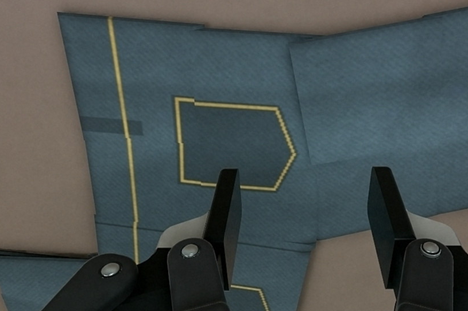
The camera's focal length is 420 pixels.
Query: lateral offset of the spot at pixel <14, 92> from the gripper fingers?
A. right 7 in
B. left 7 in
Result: B.
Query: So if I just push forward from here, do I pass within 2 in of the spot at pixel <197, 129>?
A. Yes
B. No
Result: B.
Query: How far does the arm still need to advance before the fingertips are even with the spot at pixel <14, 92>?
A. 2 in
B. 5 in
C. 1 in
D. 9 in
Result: B.
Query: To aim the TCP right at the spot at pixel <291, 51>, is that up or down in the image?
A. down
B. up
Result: B.
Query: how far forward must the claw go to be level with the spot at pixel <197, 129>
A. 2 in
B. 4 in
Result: B.
